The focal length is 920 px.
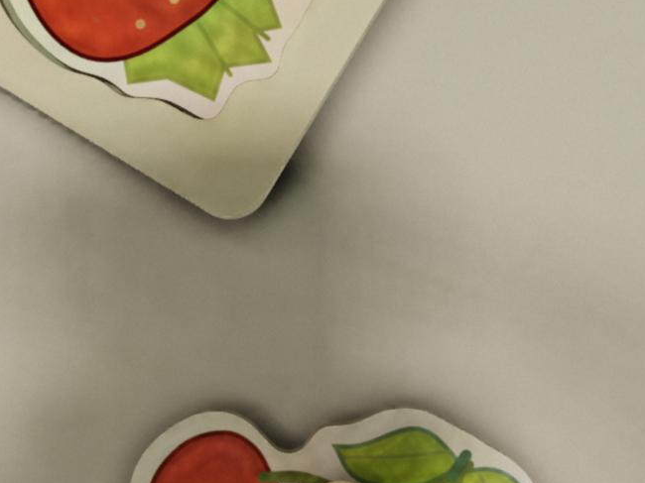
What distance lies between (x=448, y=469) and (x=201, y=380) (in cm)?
4.5

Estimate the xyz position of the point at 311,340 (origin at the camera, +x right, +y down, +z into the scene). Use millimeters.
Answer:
(-2, 17, 159)

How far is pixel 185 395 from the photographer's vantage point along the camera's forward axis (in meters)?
0.158

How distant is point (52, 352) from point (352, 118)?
0.215 feet

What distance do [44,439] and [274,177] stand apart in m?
0.060

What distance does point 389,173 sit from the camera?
161 millimetres

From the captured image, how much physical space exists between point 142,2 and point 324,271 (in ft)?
0.175

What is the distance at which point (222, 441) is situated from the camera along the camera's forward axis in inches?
6.05

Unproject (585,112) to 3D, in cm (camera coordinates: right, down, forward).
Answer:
(4.6, -2.2, 16.2)

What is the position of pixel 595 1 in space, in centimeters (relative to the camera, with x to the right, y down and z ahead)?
(4.7, -4.2, 16.3)

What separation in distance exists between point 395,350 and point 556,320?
29 millimetres

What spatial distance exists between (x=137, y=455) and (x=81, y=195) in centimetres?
4.6

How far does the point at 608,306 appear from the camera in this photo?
161mm

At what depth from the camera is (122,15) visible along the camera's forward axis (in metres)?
0.151

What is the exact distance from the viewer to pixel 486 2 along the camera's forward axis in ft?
0.533

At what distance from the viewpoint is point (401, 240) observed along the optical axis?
160mm

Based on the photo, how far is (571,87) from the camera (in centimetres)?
16.2

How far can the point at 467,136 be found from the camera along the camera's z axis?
161mm
